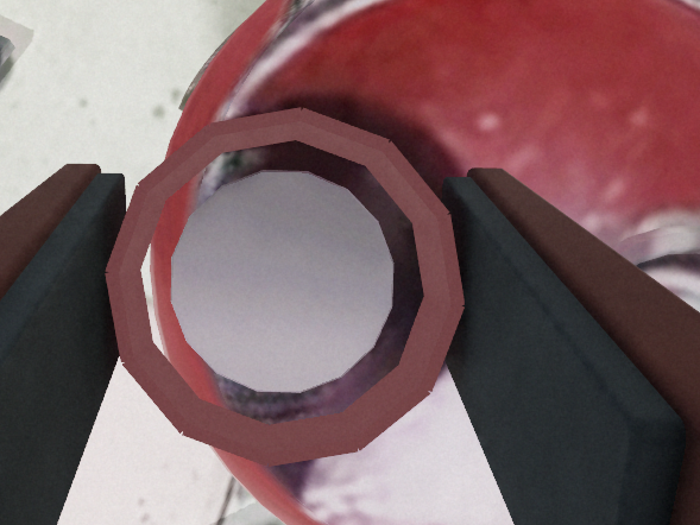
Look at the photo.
### Less than 8 cm between the lens and pixel 378,352?
No.

### Less than 20 cm between the lens and pixel 618,31?
Yes.

### Less than 5 cm between the lens and pixel 430,470?
No.

### Less than 5 cm between the lens and pixel 596,353?
No.

### Less than 3 cm between the lens and pixel 503,330?
No.

